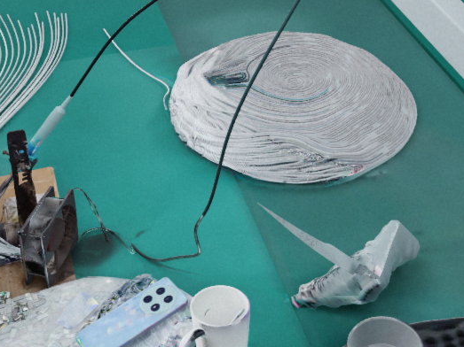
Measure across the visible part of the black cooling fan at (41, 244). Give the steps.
True size ~ 15.1 cm
Edges: (24, 275), (73, 191)
Size in pixels = sqrt((73 - 24)**2 + (275 - 191)**2) = 97 px
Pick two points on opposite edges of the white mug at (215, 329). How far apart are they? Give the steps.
True size ~ 8.1 cm
Edges: (193, 325), (248, 336)
Size in pixels = sqrt((248 - 193)**2 + (336 - 325)**2) = 56 px
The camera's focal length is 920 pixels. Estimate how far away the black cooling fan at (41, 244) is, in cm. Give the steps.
Distance = focal length * true size / size in pixels = 920 * 15.1 / 97 = 143.2 cm
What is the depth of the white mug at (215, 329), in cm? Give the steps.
Distance = focal length * true size / size in pixels = 920 * 8.1 / 56 = 133.1 cm
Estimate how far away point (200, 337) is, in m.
1.300
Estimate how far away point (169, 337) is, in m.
1.371
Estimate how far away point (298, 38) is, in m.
2.095
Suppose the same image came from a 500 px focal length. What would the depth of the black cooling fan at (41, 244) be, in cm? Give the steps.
Distance = focal length * true size / size in pixels = 500 * 15.1 / 97 = 77.8 cm
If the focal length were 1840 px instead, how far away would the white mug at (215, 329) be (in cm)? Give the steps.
Distance = focal length * true size / size in pixels = 1840 * 8.1 / 56 = 266.1 cm
